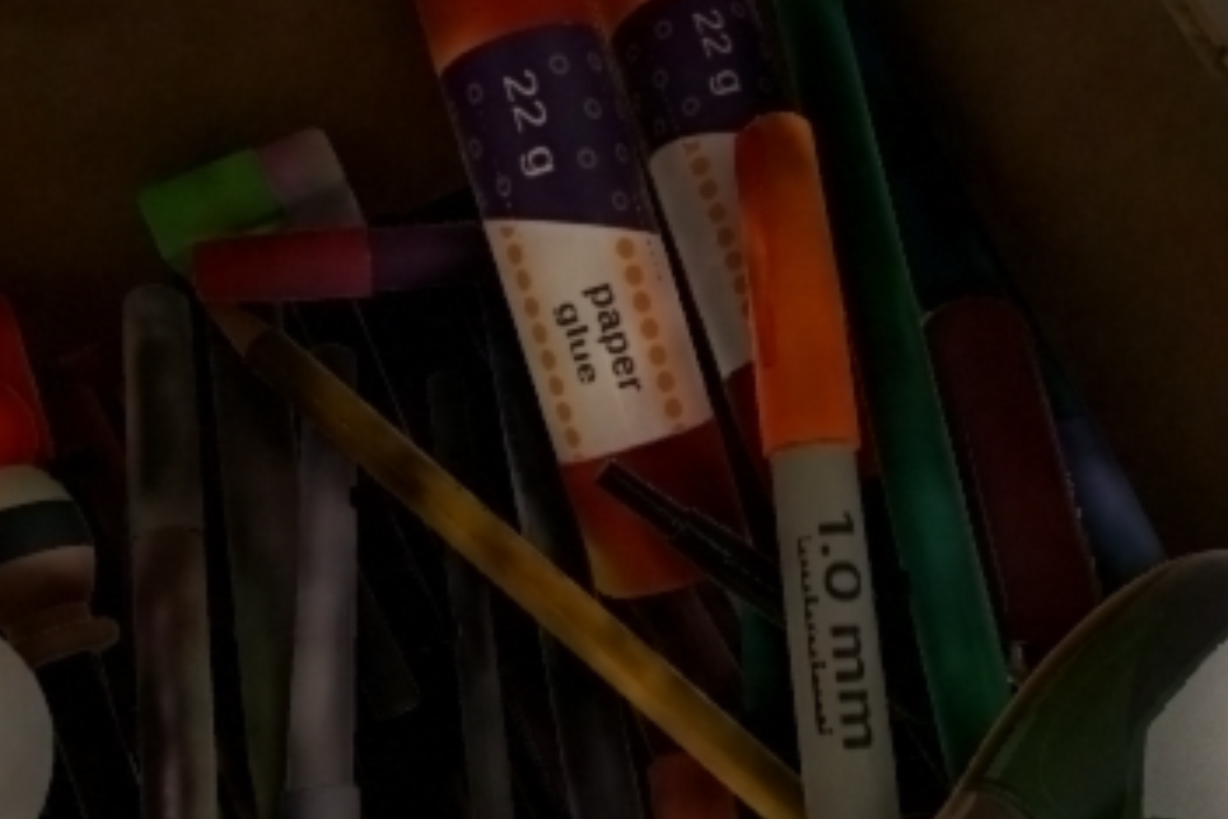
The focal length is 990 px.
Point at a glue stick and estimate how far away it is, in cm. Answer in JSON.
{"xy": [607, 239], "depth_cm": 14.1}
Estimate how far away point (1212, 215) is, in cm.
12.6
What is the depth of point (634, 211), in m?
0.14
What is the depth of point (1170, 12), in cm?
11.8
